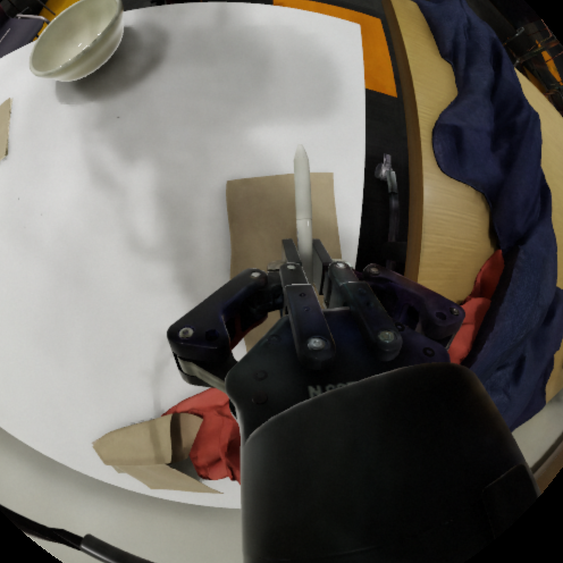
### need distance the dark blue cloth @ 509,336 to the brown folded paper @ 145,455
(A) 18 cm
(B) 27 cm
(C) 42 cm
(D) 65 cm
C

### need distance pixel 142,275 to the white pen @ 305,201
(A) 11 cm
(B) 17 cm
B

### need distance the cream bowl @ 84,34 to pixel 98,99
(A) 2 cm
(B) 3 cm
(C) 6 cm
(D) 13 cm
D

